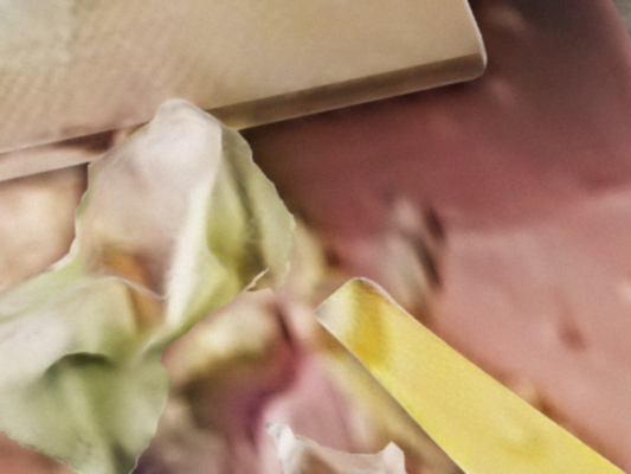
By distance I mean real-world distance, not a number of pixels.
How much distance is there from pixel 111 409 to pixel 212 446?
0.03 m

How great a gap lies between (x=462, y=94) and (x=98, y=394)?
0.13 meters

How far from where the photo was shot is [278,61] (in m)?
0.64

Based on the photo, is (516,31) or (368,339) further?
(516,31)

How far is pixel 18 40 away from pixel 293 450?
0.13 m

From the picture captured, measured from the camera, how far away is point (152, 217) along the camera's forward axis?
0.62m

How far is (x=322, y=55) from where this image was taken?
2.101 ft

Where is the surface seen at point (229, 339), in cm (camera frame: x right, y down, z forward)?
(-2.1, 2.5, 61.1)

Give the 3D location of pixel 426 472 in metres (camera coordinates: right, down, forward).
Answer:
(0.026, 0.055, 0.598)

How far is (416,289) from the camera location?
0.62 meters

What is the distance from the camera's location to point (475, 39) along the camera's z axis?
0.65m

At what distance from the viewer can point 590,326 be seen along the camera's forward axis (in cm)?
61.8

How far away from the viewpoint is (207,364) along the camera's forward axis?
607 mm

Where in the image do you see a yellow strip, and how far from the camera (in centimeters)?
(480, 408), 59.3 centimeters

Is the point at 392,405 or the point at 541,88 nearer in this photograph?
the point at 392,405

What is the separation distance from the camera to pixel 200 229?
617 mm

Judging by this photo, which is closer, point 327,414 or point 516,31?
point 327,414

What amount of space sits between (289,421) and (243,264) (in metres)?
0.04
